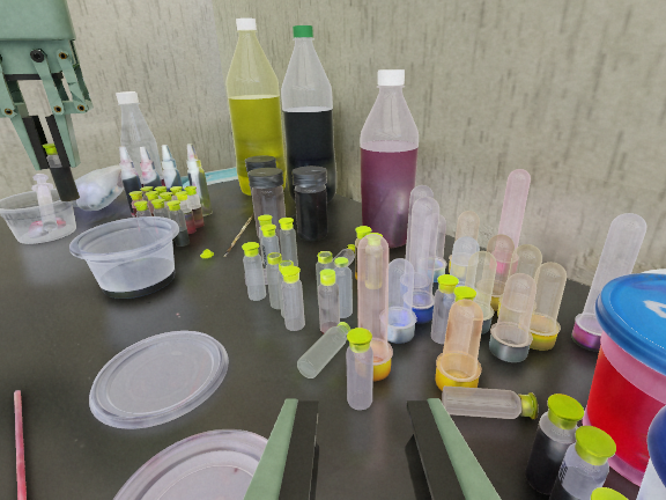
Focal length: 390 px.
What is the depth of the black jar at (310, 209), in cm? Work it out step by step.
Physical size: about 7.2 cm
Endpoints: (310, 187), (312, 240)
Size in pixels = sqrt((312 - 310)^2 + (240 - 187)^2) = 53 px
Depth = focal length * physical size / size in pixels = 390 * 7.2 / 53 = 53.0 cm
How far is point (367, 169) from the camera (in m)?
0.460
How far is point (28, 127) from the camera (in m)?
0.373
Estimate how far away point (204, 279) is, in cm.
44.0
